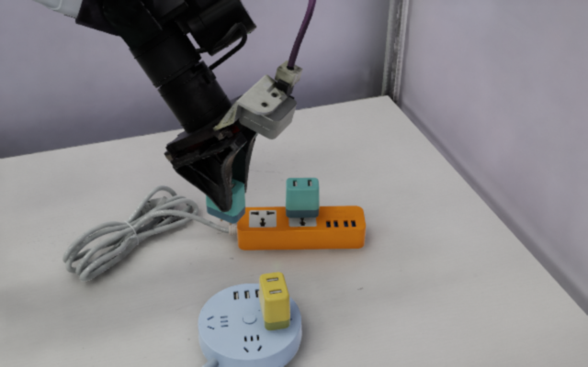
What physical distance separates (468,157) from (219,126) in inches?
19.82

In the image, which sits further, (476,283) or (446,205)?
(446,205)

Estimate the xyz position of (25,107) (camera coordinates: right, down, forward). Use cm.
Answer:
(-40.3, -11.4, 105.3)

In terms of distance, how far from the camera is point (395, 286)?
82.5 cm

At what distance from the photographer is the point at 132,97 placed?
3.600ft

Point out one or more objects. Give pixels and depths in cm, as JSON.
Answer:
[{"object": "yellow plug", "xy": [274, 315], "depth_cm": 71.4}, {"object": "orange power strip", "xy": [333, 225], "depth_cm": 86.7}, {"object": "teal plug", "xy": [302, 191], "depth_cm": 85.1}, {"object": "bundled power cord", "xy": [122, 239], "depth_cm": 86.7}]

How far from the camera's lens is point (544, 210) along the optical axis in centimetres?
90.2

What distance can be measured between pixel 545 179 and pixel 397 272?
0.750ft

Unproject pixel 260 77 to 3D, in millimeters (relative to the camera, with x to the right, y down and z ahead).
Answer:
(-55, -174, 1146)

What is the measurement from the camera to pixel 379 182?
39.22 inches

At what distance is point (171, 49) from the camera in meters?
0.69

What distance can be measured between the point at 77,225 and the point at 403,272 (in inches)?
16.67

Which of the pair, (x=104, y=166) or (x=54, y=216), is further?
(x=104, y=166)

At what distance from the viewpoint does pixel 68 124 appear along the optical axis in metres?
1.09

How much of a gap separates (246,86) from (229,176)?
430 millimetres

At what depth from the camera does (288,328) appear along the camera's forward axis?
733 mm

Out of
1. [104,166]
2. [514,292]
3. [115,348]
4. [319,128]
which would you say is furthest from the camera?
[319,128]

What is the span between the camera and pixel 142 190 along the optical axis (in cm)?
97.7
